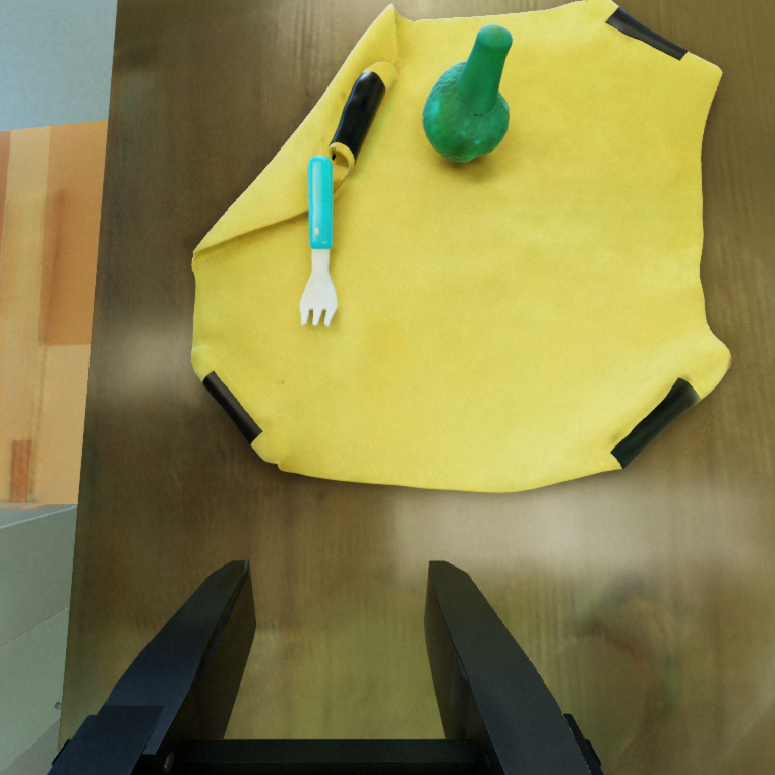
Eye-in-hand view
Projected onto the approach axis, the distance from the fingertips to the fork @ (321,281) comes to 11.4 cm.
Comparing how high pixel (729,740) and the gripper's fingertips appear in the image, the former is lower.
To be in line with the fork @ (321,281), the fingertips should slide 1.8 cm to the left.
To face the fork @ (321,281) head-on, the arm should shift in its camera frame up.
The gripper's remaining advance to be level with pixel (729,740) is 3.0 cm.
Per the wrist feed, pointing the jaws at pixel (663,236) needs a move up.
